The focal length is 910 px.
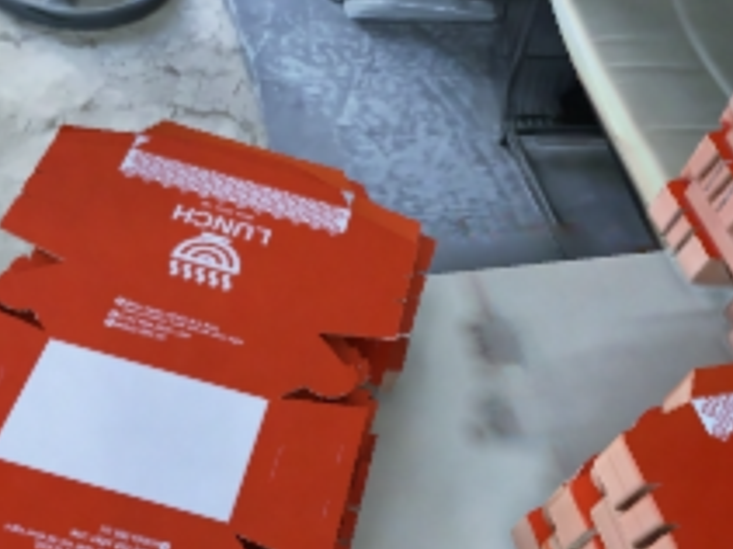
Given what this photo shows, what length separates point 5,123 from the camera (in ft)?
6.477

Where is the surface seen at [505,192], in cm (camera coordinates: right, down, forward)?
(31.2, -17.4, 212.7)

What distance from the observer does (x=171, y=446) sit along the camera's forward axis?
597 millimetres

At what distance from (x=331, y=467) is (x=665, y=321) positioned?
48.7 centimetres

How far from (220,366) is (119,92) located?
1.594 meters

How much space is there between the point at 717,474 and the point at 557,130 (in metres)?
1.805

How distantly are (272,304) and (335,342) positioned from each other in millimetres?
56

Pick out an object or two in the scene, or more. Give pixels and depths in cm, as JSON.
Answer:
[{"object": "flattened box", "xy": [126, 474], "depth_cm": 57.7}]

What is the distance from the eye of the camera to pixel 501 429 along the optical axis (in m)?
0.825

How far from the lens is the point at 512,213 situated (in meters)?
2.087

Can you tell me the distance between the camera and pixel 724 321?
0.974m

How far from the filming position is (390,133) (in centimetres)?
218.5

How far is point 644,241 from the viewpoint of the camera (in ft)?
6.918

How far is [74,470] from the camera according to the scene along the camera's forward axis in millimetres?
571

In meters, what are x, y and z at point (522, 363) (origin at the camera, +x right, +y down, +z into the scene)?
(0.150, 0.089, 0.881)
